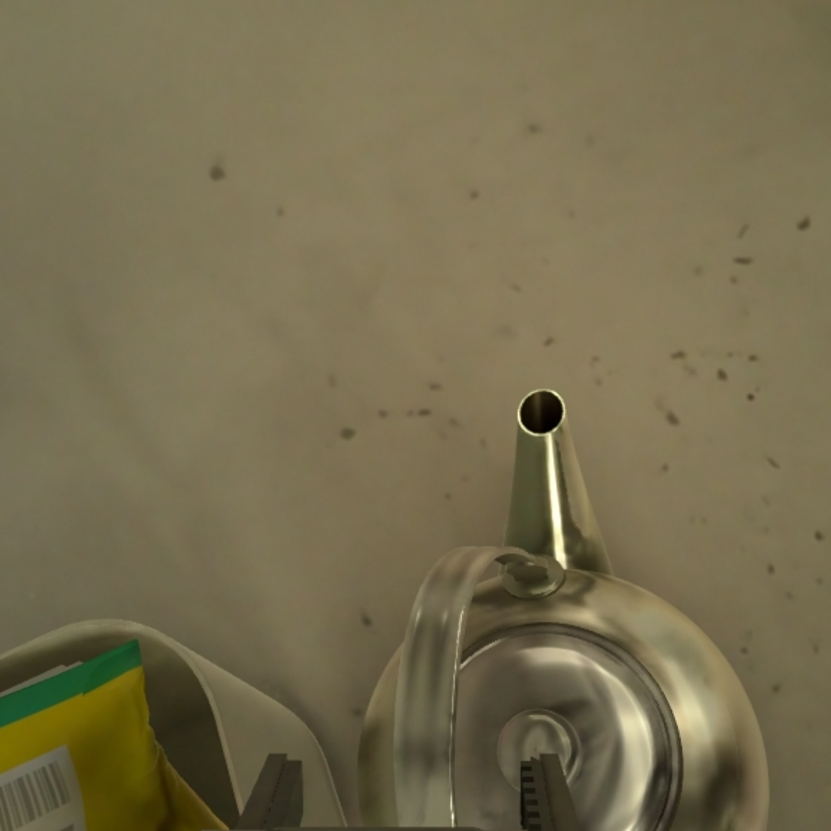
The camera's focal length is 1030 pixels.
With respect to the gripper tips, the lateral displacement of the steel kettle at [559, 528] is 4 centimetres to the right.
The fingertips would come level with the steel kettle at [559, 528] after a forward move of 13 centimetres.
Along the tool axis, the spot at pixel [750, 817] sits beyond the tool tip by 8 centimetres.
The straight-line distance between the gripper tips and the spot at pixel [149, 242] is 37 centimetres.
